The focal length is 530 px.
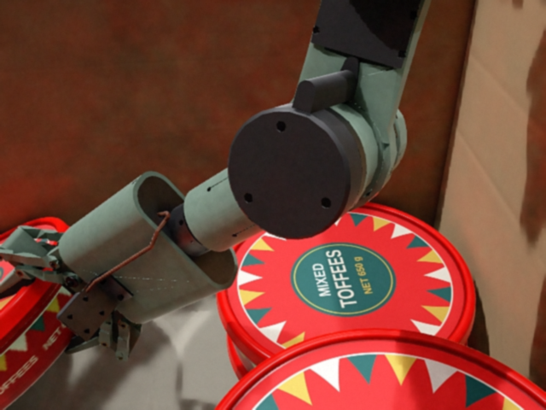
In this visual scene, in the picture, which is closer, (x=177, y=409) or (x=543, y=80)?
(x=543, y=80)

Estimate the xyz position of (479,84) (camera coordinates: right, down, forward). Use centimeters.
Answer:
(18.4, -10.7, 47.5)

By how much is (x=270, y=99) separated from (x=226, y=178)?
22.1 cm

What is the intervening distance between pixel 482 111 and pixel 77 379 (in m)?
0.49

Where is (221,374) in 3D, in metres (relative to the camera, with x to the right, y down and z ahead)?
(-0.056, 0.183, 0.575)

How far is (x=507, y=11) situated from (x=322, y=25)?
24.3 centimetres

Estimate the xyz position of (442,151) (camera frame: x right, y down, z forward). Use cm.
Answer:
(17.9, -5.6, 56.4)

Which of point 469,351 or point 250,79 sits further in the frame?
point 250,79

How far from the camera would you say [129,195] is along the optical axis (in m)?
0.34

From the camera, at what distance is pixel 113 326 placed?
45.4cm

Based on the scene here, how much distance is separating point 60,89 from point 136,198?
0.742 feet

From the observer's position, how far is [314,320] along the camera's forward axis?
465 millimetres

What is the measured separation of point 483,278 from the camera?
0.49 m

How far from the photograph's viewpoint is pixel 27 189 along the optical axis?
0.57 metres

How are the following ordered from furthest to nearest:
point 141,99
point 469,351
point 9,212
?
point 9,212 → point 141,99 → point 469,351

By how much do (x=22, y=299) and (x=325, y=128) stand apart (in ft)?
1.08

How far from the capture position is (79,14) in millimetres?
465

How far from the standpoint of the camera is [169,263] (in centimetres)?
36.1

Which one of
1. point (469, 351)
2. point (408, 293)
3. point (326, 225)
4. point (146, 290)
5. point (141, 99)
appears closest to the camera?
point (326, 225)

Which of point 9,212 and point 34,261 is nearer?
point 34,261

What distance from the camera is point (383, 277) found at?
50.5 cm

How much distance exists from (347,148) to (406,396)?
19.4cm

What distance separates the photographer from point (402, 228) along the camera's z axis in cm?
56.0
